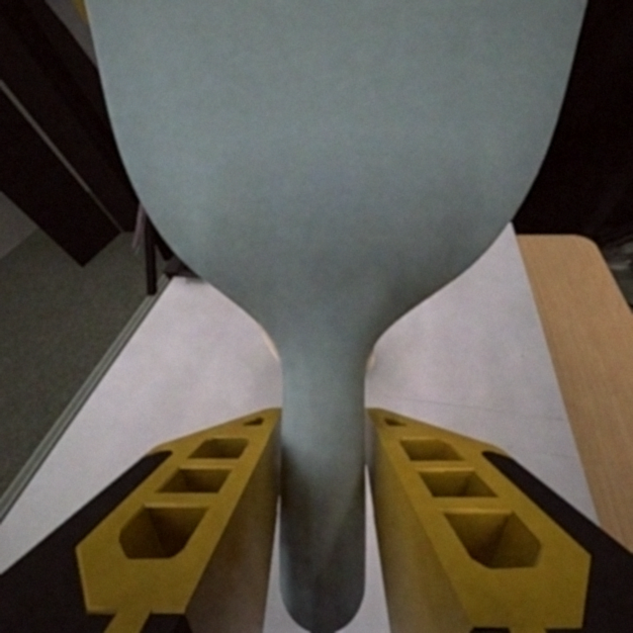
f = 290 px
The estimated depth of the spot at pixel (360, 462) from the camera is 7.4 cm.
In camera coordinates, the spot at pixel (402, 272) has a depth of 5.0 cm.
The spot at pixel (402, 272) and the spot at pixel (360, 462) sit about 5.1 cm from each other.
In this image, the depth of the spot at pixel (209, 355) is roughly 35.7 cm.
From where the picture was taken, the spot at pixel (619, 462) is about 24.1 cm away.
